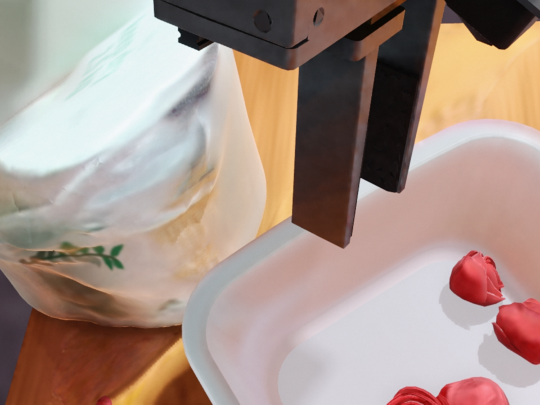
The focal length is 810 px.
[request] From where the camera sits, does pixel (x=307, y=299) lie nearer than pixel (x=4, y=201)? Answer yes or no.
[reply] no
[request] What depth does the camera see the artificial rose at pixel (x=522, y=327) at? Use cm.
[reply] about 39.7 cm
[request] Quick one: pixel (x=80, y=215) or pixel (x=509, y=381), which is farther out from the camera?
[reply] pixel (x=509, y=381)
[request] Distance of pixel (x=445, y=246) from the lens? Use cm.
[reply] about 45.3 cm
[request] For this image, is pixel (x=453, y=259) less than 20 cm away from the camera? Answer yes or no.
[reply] no
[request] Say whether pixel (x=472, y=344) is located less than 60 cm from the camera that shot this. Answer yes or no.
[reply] yes
